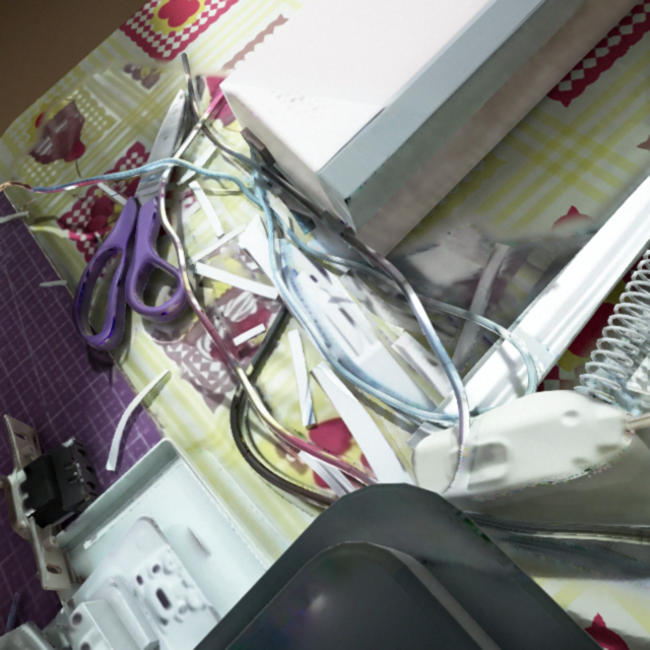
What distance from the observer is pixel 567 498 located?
22.0 centimetres

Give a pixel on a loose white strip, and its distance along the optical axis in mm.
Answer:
(332,475), 275 mm

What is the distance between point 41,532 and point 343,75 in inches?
10.30

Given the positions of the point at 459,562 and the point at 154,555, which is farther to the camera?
the point at 154,555

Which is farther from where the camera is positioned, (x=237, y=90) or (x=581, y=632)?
(x=237, y=90)

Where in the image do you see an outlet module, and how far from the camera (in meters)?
(51, 479), 0.299 meters

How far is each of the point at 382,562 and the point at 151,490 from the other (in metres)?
0.215

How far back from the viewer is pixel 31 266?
398mm

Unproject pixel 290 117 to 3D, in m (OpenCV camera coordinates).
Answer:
(-0.016, -0.096, 0.281)

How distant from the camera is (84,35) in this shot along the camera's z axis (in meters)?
1.857

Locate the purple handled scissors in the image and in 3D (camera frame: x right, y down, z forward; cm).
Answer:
(134,260), at (-11.0, -3.7, 35.1)

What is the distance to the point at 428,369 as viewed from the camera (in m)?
0.280

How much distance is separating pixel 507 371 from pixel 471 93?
0.119m

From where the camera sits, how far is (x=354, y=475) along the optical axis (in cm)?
26.9

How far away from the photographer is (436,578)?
0.431ft

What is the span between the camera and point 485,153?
0.316 meters

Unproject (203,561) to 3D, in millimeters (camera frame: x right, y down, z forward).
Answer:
(-56, 108, 277)

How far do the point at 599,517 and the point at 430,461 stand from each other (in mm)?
65

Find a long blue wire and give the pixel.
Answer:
(52,189)

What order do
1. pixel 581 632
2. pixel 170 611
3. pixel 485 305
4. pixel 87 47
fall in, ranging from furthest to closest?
pixel 87 47 → pixel 485 305 → pixel 170 611 → pixel 581 632

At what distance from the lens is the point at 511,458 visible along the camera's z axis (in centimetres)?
22.1
